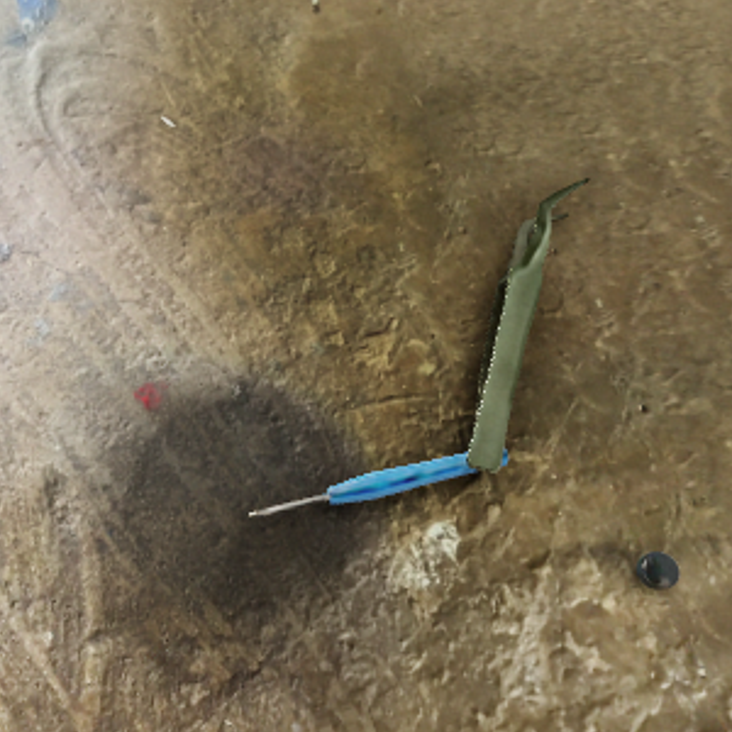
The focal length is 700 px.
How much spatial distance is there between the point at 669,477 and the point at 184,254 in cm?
17.1

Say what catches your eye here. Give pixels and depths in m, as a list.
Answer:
- green tweezers (520, 274): 0.246 m
- light blue screwdriver (450, 469): 0.214 m

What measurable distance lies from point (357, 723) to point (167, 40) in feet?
0.873

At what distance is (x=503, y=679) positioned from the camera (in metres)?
0.196

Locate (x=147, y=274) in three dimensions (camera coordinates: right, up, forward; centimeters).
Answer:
(-7.7, 3.0, 23.6)

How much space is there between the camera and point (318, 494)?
0.209m

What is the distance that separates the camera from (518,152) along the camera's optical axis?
0.290m

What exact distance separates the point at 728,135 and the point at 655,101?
0.029 metres

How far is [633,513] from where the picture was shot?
0.746 feet

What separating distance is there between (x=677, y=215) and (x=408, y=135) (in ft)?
0.321

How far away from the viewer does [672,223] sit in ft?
0.932

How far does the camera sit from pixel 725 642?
214mm

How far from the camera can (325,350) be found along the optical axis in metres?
0.234

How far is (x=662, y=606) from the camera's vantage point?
0.706 feet

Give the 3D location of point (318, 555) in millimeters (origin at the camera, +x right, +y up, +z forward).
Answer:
(-15, -56, 200)
